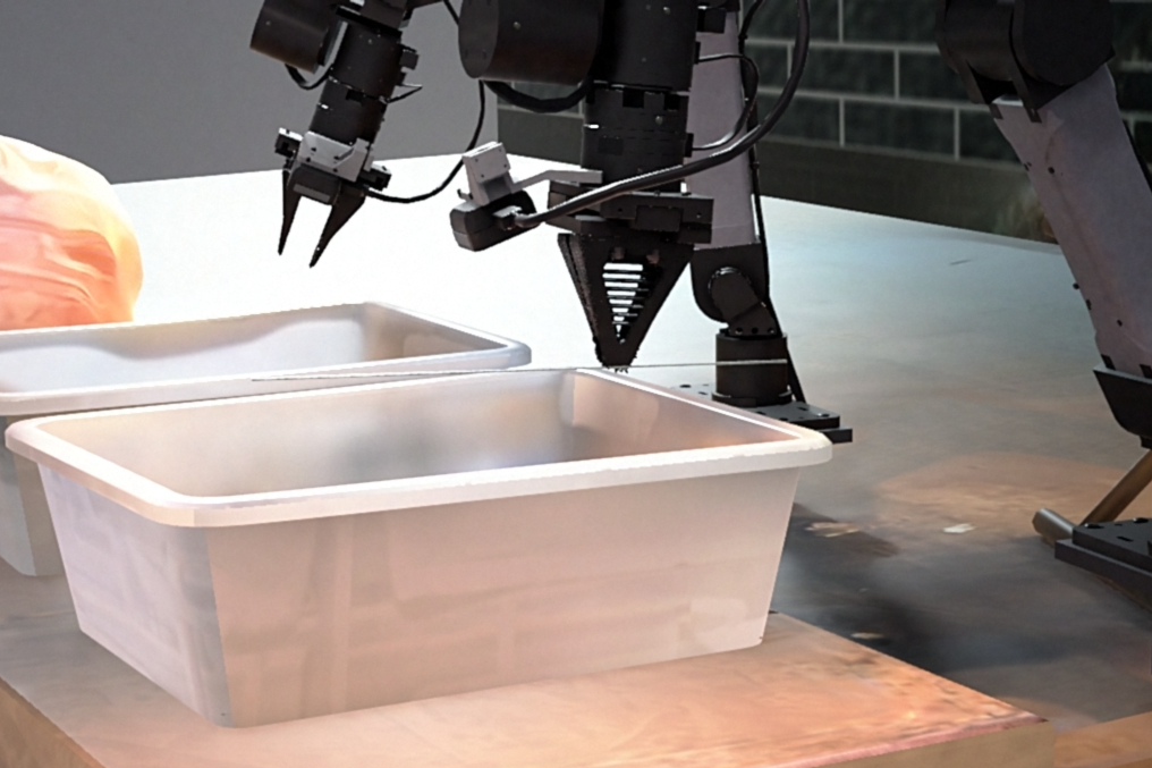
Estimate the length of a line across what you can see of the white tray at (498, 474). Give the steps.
Real size ≈ 42.9 cm
Edge pixels: (68, 580), (791, 507)
Size in pixels = √((791 − 68)² + (580 − 507)²) = 727 px
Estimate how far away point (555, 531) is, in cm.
135.9
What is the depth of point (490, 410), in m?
1.646
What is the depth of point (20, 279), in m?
2.320
